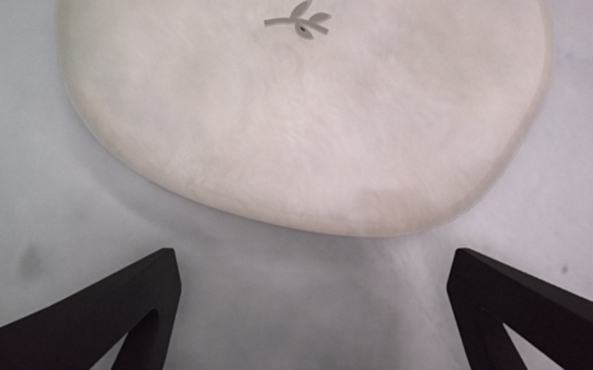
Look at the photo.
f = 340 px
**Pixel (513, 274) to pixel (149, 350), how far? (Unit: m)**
About 0.075 m, straight-line.

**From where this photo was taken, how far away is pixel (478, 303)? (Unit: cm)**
About 7.5 cm from the camera.

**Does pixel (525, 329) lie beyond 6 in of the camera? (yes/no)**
no

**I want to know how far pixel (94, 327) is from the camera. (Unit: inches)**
It's roughly 2.1 in from the lens.

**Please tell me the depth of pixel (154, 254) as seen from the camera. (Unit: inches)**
Around 3.1 in.

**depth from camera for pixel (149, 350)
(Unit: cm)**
I'd estimate 7.2 cm.

